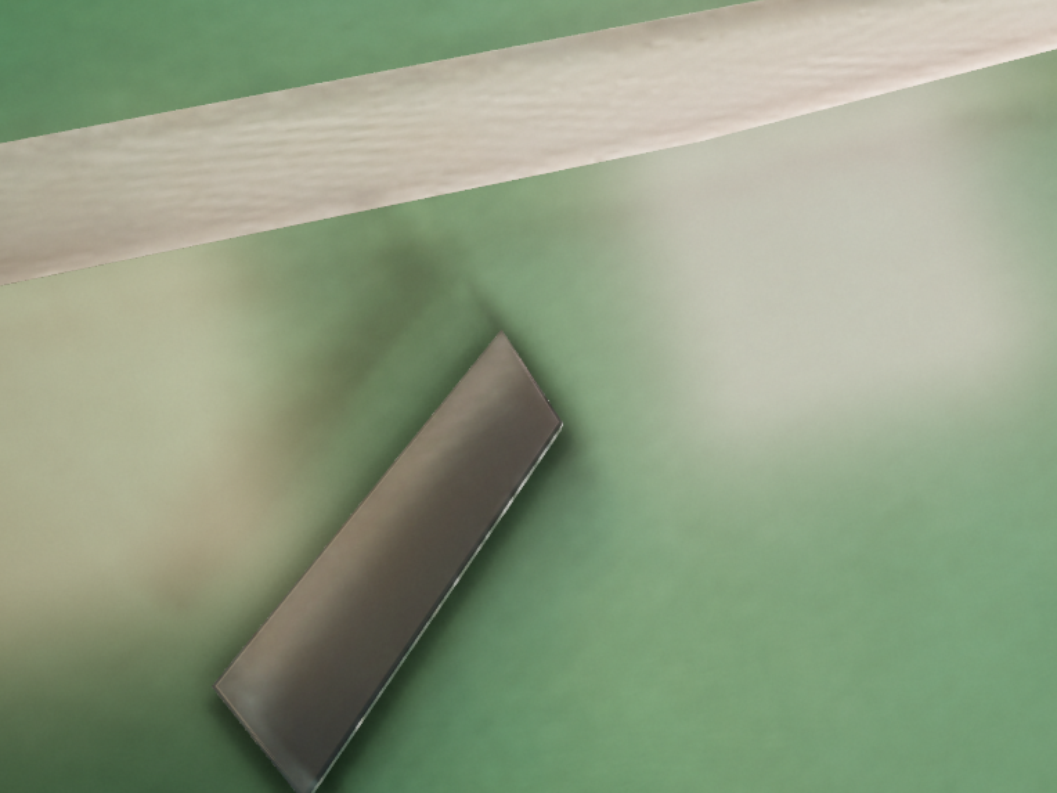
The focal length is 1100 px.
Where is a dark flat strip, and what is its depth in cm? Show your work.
Position in the image: (329, 688)
Edge pixels: (258, 746), (521, 360)
Size in the image = √((521 − 258)² + (746 − 360)²) = 467 px
Physical size ≈ 11.8 cm
Depth = focal length × physical size ÷ size in the image = 1100 × 11.8 ÷ 467 = 27.8 cm
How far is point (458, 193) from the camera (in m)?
0.31
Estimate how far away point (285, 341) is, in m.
0.30
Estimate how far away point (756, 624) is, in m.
0.30
